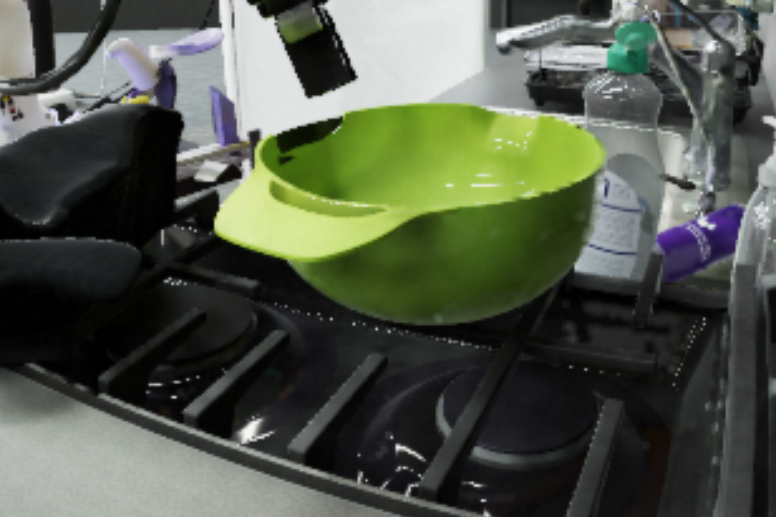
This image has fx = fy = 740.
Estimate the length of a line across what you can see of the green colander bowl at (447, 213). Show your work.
Real size ≈ 17.7 cm
Opposite edges: (217, 214), (599, 214)
Apparent size = 599 − 217 = 382 px
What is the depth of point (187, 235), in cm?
58.0
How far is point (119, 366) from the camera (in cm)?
33.4
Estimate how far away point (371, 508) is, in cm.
26.0
